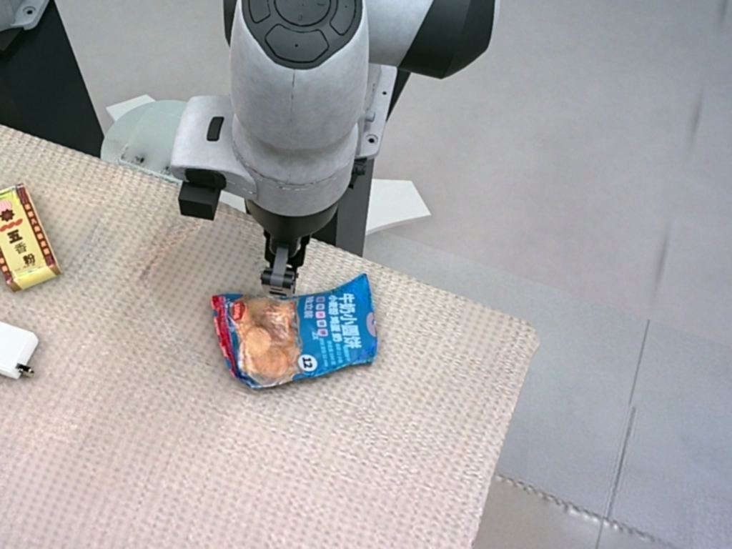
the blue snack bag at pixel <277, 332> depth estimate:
0.912 m
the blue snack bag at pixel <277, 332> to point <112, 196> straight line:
0.289 m
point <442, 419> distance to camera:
0.925 m
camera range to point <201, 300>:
0.971 m
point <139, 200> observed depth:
1.025 m
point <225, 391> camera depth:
0.924 m
